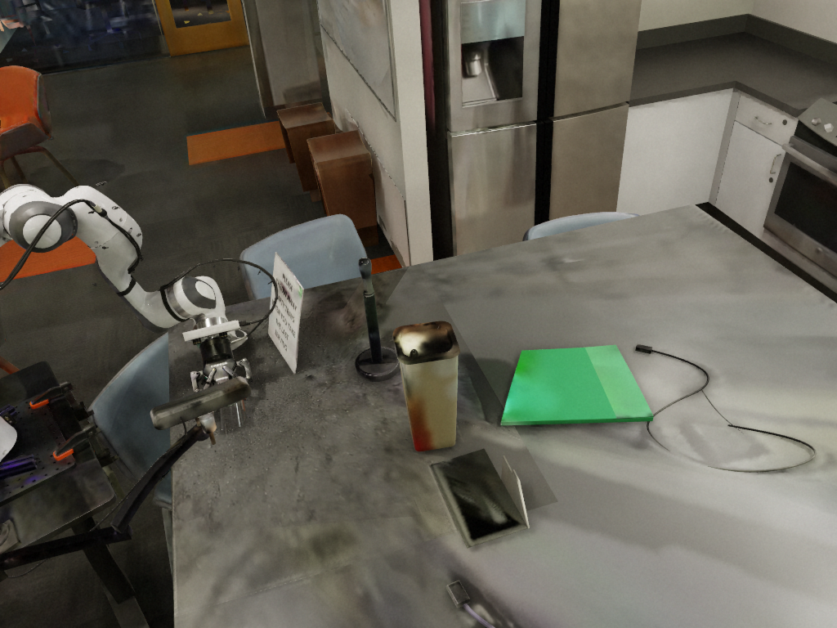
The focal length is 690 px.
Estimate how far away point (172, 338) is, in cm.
196.6
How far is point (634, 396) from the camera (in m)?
1.645
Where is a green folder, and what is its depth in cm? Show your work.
Position in the image: (577, 379)
Endpoints: (510, 386), (636, 383)
Size in the image = sqrt((636 - 510)^2 + (386 - 383)^2) = 126 px
Actual size: about 30.6 cm
Distance from the camera = focal length * actual size / size in the image = 690 * 30.6 / 126 = 167.6 cm
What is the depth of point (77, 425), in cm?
167.4
